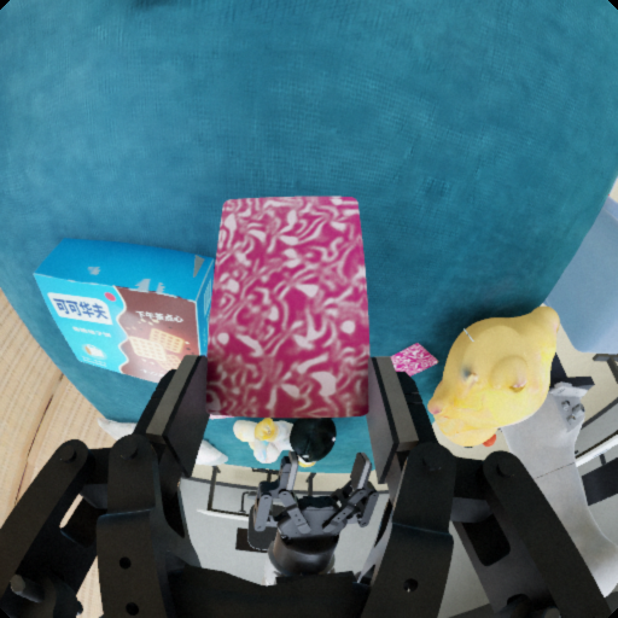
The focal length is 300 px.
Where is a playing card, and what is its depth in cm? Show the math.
Location: (298, 255)
Opposite edges: (211, 307), (368, 307)
Span in pixels = 368 - 211 = 157 px
Physical span ≈ 5.7 cm
Distance = focal length * physical span / span in pixels = 300 * 5.7 / 157 = 10.9 cm
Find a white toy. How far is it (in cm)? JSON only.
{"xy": [264, 442], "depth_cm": 41.6}
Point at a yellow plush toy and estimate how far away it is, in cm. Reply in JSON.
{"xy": [483, 377], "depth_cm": 20.8}
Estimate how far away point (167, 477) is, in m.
0.063
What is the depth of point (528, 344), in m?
0.217
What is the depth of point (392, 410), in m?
0.073
